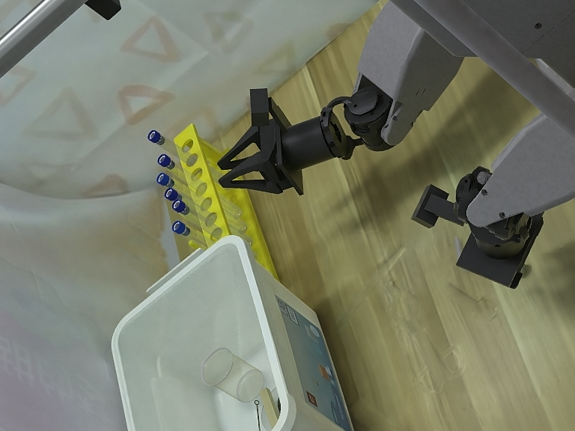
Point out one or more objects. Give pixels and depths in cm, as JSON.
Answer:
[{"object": "blue capped test tube", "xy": [211, 227], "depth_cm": 244.7}, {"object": "wooden test tube clamp", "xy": [264, 393], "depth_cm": 234.1}, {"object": "clear beaker", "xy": [215, 372], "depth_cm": 239.4}]

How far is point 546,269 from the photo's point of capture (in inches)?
85.24

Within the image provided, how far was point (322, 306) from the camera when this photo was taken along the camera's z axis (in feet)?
7.855

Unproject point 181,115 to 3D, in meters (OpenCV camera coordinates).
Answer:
(-0.154, -0.146, 2.669)

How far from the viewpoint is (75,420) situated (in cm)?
222.6

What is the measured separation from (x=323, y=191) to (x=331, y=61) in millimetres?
224

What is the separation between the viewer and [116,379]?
2.364 metres

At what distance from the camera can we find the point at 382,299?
7.628ft

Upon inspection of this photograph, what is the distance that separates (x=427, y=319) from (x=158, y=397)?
36.3 cm

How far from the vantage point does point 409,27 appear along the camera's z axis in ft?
7.312

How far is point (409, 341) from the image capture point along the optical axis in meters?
2.259

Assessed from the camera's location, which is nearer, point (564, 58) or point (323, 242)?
point (564, 58)

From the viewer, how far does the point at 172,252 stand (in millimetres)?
2832

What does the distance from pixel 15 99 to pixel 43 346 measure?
1.472 ft

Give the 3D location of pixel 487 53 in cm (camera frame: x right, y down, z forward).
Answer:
(14.2, -11.5, 129.6)

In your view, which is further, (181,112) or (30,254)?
(181,112)

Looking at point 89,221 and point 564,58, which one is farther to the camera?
point 89,221

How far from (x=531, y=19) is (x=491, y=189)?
18.0 centimetres
